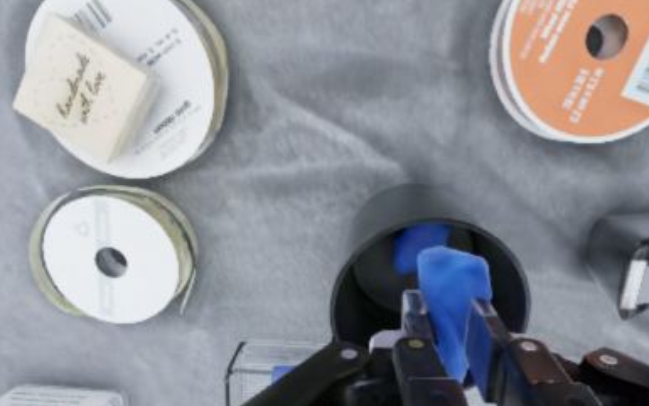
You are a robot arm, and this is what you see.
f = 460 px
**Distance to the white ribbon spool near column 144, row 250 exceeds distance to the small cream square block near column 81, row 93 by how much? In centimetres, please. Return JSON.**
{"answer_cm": 4.3}

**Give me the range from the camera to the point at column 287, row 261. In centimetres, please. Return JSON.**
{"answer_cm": 29.4}

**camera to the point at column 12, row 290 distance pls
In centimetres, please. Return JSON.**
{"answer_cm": 31.5}

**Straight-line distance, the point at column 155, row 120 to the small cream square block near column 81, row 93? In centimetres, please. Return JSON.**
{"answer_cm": 3.6}

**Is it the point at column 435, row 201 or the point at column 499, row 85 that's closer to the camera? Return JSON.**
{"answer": "point at column 435, row 201"}

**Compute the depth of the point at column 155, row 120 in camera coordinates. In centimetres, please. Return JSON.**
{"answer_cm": 26.1}

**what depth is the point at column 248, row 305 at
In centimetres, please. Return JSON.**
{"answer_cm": 30.3}

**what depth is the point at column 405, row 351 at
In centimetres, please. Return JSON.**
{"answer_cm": 11.3}

